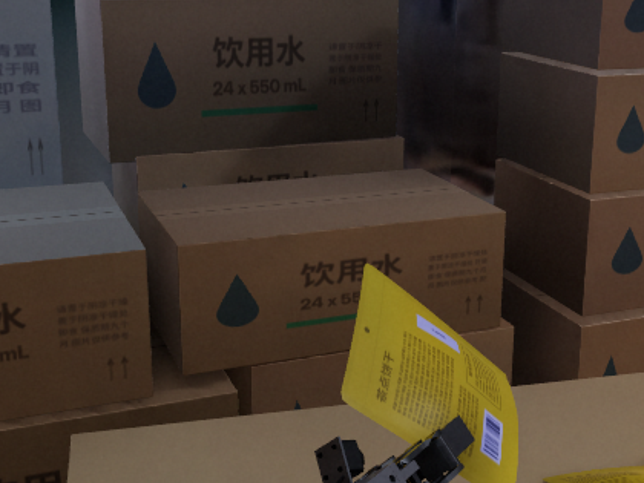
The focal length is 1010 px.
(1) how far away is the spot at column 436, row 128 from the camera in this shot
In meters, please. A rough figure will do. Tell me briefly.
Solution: Looks like 2.6 m.
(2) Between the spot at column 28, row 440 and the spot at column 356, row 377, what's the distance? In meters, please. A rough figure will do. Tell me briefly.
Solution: ~0.9 m
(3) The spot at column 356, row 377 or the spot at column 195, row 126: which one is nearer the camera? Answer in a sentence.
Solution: The spot at column 356, row 377 is closest.
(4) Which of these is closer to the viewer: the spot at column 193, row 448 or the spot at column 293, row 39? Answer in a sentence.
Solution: It looks like the spot at column 193, row 448 is nearer.
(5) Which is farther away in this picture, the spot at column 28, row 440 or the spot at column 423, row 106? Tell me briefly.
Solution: the spot at column 423, row 106
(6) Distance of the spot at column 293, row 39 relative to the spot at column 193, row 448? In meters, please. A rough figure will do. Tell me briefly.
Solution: Roughly 1.0 m in a straight line.
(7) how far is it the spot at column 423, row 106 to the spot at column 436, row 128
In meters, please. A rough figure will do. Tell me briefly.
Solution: Just about 0.1 m.
